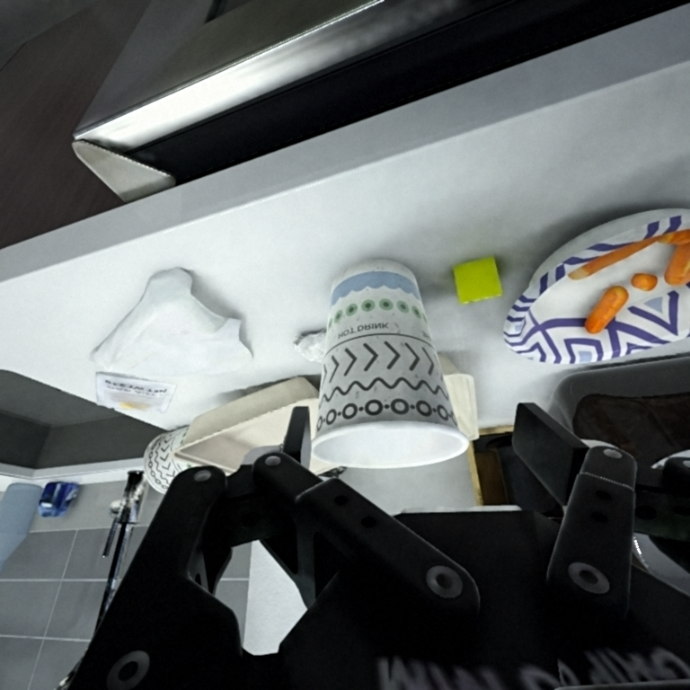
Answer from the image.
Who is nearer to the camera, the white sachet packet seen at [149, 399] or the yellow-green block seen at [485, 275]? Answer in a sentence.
The yellow-green block is nearer.
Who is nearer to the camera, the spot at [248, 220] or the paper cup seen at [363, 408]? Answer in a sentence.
The paper cup seen at [363, 408] is nearer.
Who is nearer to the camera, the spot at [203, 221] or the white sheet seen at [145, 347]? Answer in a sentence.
The spot at [203, 221] is nearer.
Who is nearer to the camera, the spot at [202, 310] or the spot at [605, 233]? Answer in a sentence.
The spot at [605, 233] is nearer.
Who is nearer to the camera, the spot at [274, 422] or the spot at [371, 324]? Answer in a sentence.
The spot at [371, 324] is nearer.
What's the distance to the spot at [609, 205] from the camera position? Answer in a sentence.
I'd estimate 8.1 inches.
